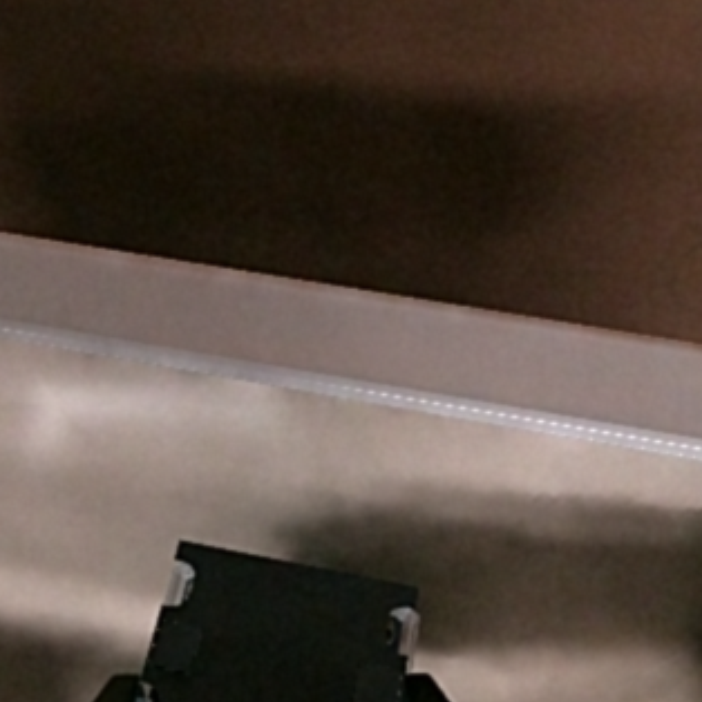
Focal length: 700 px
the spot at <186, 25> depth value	15cm.
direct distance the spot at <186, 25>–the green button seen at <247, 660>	12cm.
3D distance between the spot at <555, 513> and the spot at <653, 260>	9cm.
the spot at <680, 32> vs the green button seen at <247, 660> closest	The green button seen at <247, 660>.
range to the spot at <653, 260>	17cm.
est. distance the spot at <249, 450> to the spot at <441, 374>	4cm.
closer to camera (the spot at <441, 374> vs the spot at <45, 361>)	The spot at <441, 374>.
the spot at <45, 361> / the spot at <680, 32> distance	12cm.
